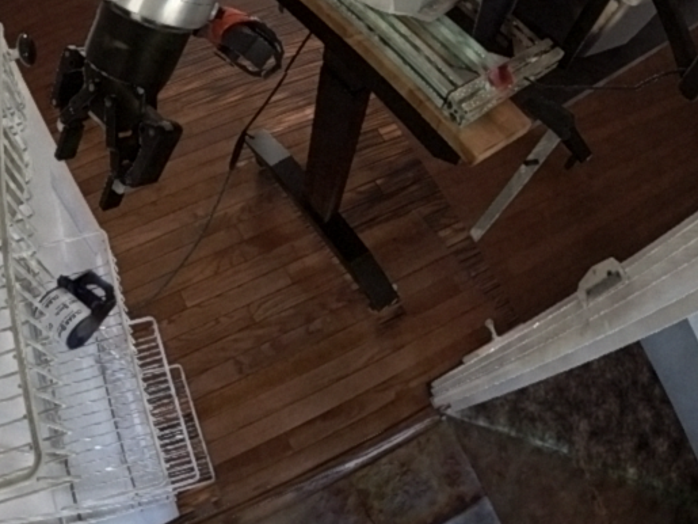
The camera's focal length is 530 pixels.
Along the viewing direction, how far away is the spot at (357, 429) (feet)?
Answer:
4.3 ft.
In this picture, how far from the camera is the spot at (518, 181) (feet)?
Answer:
2.5 ft.
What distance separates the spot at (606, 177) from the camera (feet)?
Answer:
5.9 ft.
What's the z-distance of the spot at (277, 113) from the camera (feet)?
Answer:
5.4 ft.
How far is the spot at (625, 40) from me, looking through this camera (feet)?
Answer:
2.8 ft.
